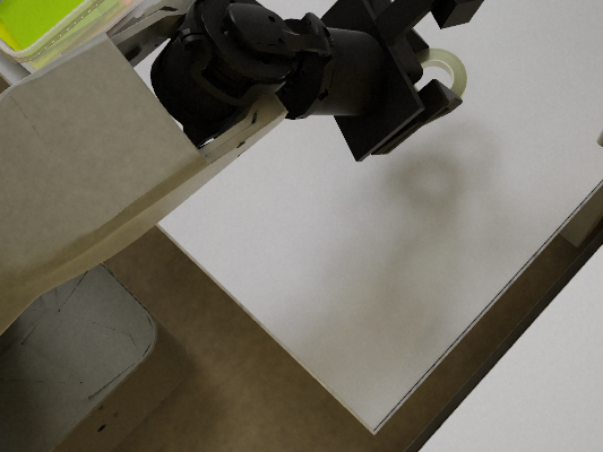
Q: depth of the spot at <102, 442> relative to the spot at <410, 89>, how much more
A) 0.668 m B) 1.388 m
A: A) 0.668 m
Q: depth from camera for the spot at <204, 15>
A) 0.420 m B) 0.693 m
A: A) 0.420 m
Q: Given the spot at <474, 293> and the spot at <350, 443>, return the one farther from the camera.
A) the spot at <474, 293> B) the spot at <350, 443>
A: B) the spot at <350, 443>
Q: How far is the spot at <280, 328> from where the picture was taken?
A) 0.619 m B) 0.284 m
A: A) 0.619 m
